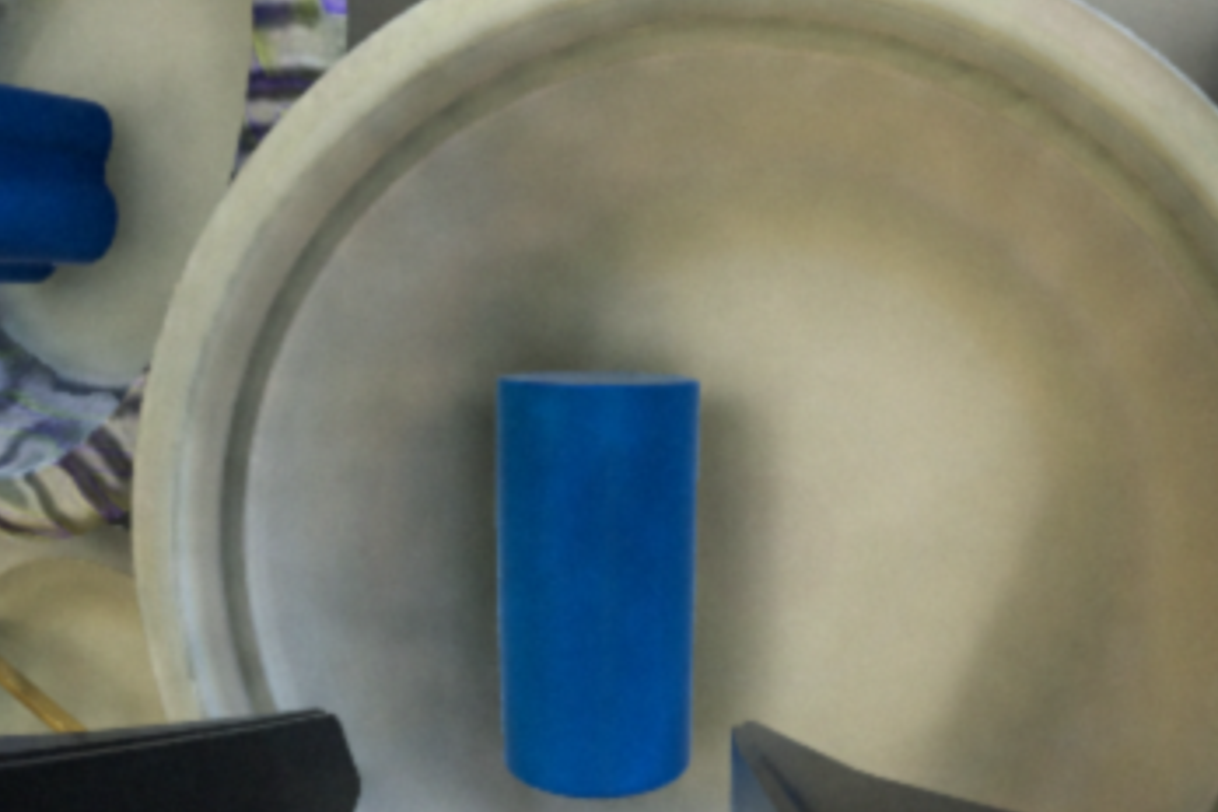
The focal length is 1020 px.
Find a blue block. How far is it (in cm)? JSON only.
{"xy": [628, 705], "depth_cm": 13.9}
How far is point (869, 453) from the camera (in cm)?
15.2
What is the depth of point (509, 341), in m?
0.159
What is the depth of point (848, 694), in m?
0.159
